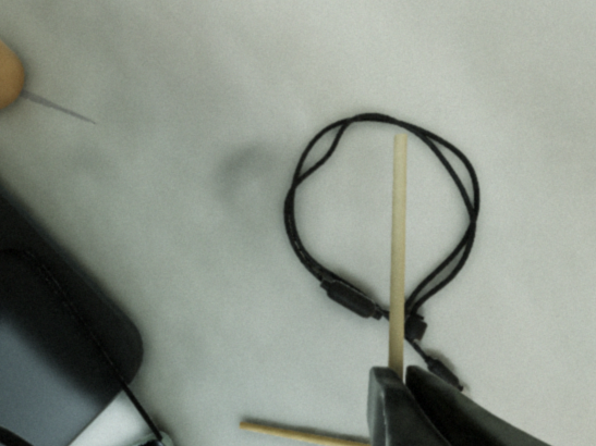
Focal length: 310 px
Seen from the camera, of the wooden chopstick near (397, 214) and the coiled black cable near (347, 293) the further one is the coiled black cable.
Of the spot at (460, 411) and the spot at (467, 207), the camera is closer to the spot at (460, 411).
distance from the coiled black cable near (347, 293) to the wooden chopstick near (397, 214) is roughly 112 millimetres
